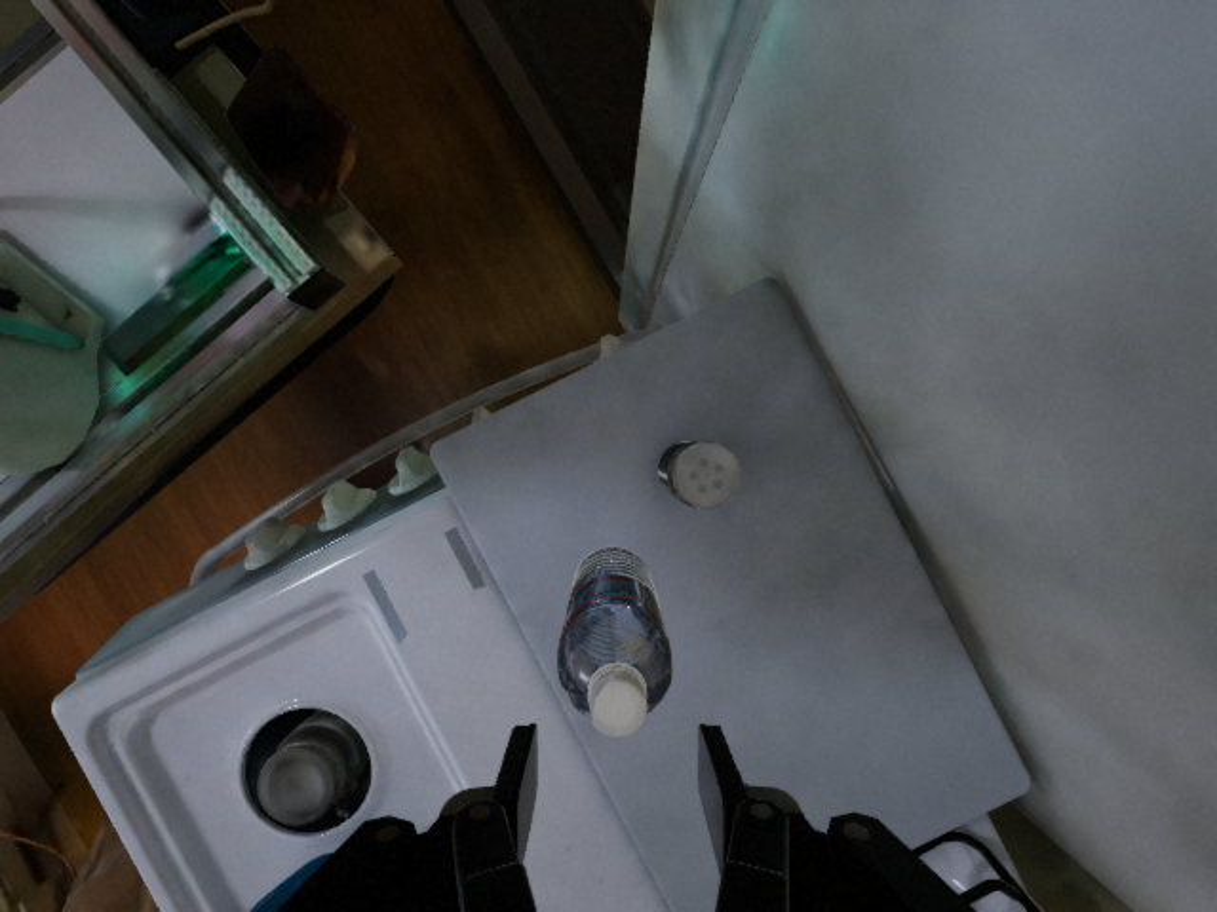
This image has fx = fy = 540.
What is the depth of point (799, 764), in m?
0.41
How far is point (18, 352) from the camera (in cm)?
38.6
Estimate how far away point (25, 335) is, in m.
0.39
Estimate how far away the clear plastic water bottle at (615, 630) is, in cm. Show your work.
Real span ~ 4.8 cm
Edges: (561, 634), (663, 627)
Span in pixels = sqrt((663 - 561)**2 + (634 - 627)**2) = 102 px
Depth = focal length * real span / span in pixels = 540 * 4.8 / 102 = 25.4 cm
